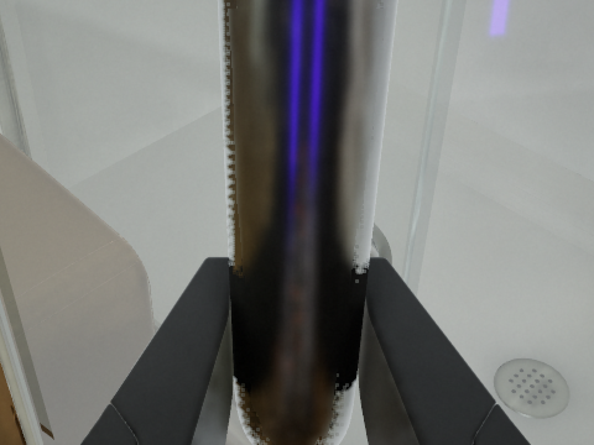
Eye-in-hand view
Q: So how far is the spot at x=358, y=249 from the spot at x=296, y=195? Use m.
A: 0.014 m
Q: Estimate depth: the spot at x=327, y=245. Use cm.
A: 10.4 cm
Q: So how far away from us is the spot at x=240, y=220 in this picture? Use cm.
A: 10.5 cm
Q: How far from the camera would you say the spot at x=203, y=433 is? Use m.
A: 0.104 m
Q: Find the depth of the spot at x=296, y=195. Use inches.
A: 3.9 in
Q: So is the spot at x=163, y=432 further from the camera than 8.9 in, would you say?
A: No
